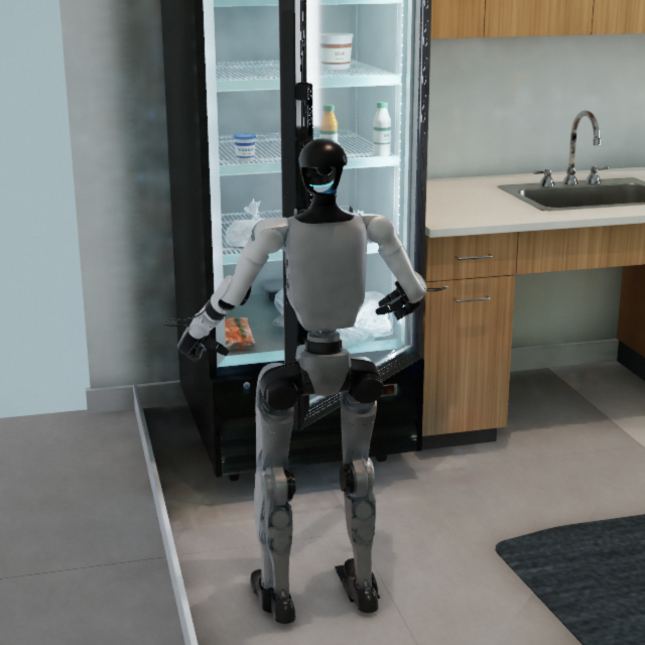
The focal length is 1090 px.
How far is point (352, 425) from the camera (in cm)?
297.8
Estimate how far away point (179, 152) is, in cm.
371.5
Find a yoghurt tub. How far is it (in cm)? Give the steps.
Location: (242, 151)
Edges: (244, 133), (244, 160)
Size in the image = 160 - 133 = 27 px
Actual size: about 9.0 cm
Depth = focal length * actual size / size in the image = 1090 * 9.0 / 27 = 363.3 cm
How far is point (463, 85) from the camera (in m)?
4.30
